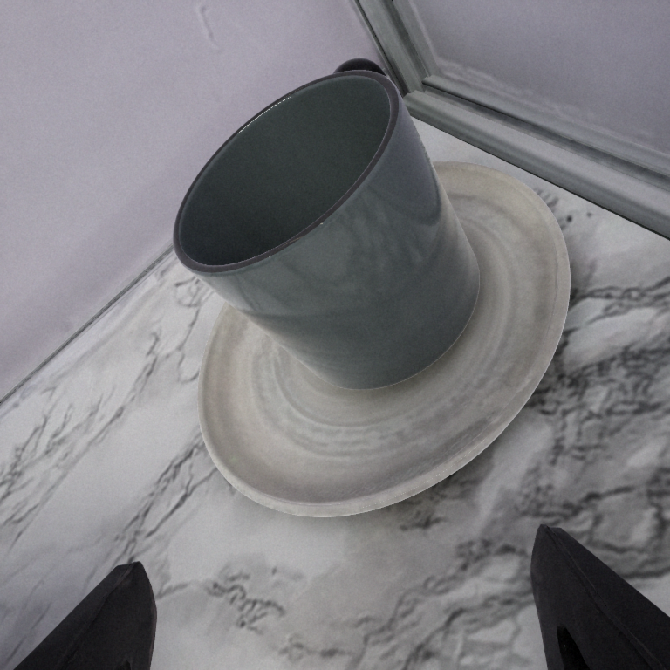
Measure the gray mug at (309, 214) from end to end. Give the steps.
Actual span ~ 12.5 cm
Edge pixels: (255, 114), (400, 381)
Span in pixels = sqrt((400 - 255)**2 + (381 - 114)**2) = 304 px
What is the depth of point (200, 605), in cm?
22.5
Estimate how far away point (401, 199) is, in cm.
16.7
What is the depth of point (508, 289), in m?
0.219
